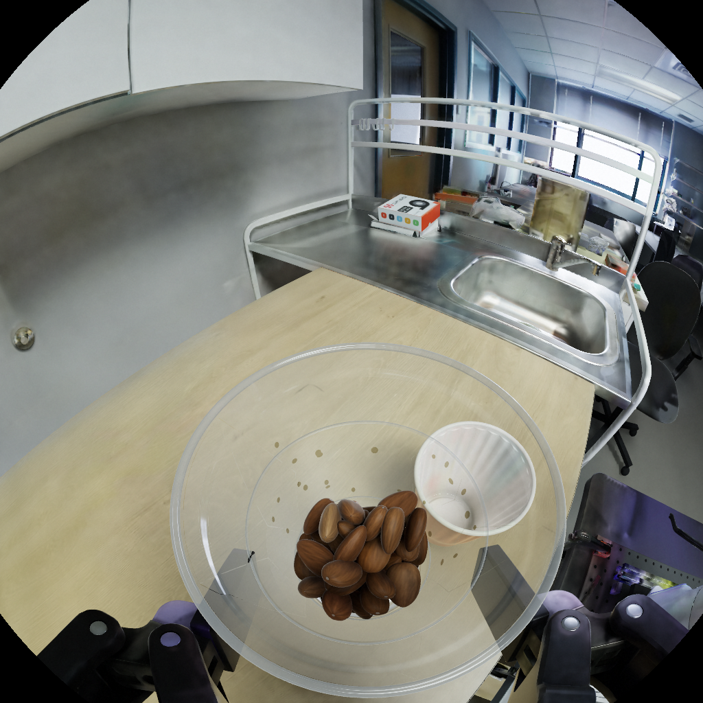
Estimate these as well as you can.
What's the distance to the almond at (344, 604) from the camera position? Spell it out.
ninety-three millimetres
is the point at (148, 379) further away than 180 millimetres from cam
yes
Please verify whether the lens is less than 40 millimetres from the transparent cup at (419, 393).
no
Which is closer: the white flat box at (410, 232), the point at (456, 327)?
the point at (456, 327)
